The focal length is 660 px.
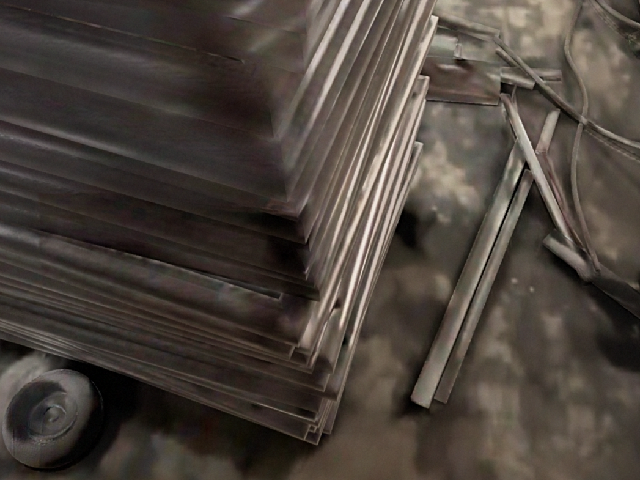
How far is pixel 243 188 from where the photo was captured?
0.248 meters

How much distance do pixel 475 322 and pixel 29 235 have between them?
434 mm

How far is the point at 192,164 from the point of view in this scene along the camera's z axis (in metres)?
0.247

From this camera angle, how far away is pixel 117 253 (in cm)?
35.8

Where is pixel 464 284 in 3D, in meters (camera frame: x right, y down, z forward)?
(0.147, 0.045, 0.664)

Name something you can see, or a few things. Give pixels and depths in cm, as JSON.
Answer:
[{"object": "grey wheel", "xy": [44, 430], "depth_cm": 61.6}]

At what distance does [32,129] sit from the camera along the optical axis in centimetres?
27.9

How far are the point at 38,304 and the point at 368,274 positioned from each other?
253 millimetres

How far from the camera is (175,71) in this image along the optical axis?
21.6 centimetres

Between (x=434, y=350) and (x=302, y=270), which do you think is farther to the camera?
(x=434, y=350)

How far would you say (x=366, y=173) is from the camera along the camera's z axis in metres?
0.390

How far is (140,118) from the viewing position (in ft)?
0.797

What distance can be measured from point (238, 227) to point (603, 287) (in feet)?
1.608

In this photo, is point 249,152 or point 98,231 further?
point 98,231

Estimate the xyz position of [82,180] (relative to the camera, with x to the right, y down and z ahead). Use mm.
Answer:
(-105, -27, 296)

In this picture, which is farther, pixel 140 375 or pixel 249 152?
pixel 140 375

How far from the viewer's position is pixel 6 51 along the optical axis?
0.231 meters

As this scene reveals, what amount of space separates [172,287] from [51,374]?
35.0cm
